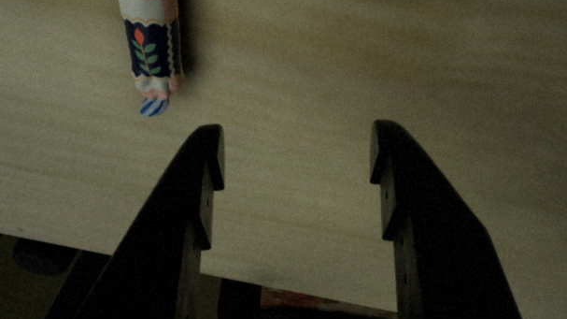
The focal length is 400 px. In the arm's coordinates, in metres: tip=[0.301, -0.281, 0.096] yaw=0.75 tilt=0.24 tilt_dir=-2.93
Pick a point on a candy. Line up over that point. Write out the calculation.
Candy: pixel (157, 82)
Going straight down, the gripper lands at: (312, 32)
Offset right in the picture ≈ -0.041 m
Offset up in the picture ≈ -0.013 m
Picture right, in the arm's axes = (cos(yaw), sin(yaw)) = (cos(0.75), sin(0.75)) = (0.732, 0.682)
Picture up, in the arm's axes = (-sin(yaw), cos(yaw)) = (-0.682, 0.732)
Move = offset right × picture right + offset up × picture up = -0.041 × (0.732, 0.682) + (-0.013) × (-0.682, 0.732) = (-0.021, -0.037) m
New position = tip + move = (0.301, -0.281) + (-0.021, -0.037) = (0.280, -0.318) m
Distance to move = √((-0.021)² + (-0.037)²) = 0.043 m
Lined up before the move (within 0.02 m)? 0.043 ≥ 0.02, so no
